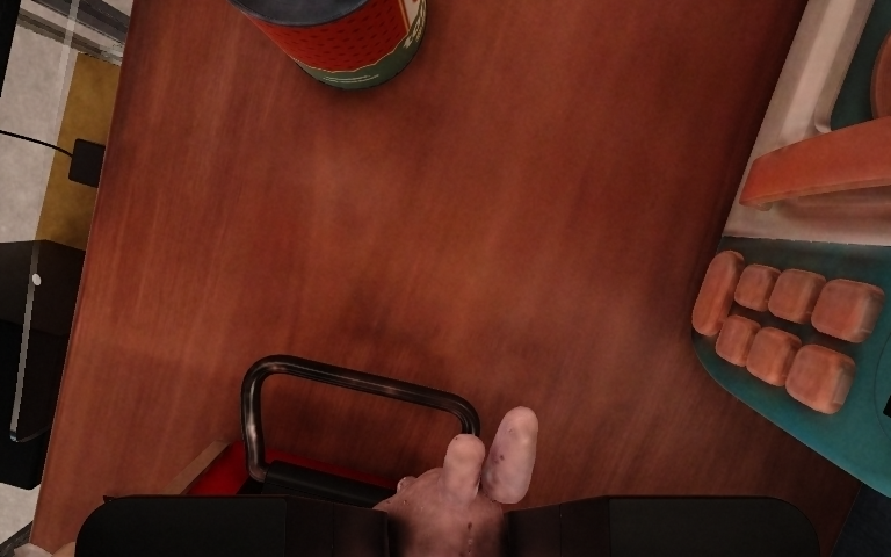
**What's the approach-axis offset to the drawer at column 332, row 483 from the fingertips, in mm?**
76 mm

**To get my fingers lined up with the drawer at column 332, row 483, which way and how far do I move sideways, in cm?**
left by 4.9 cm

